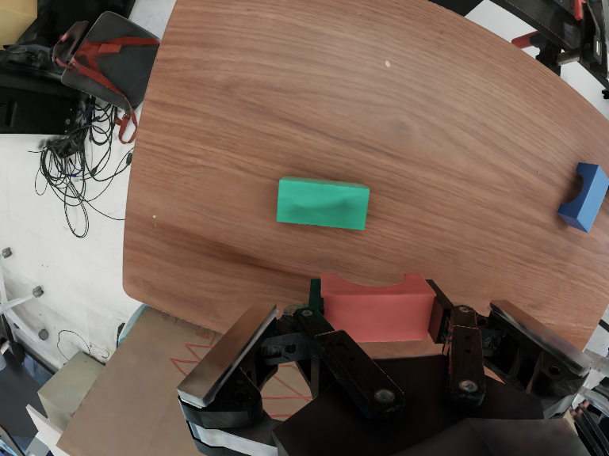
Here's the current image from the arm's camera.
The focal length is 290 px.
The gripper-frame move from the fingertips to the blue arch at (588, 210) is nine inches to the right, two inches up and one inch forward.
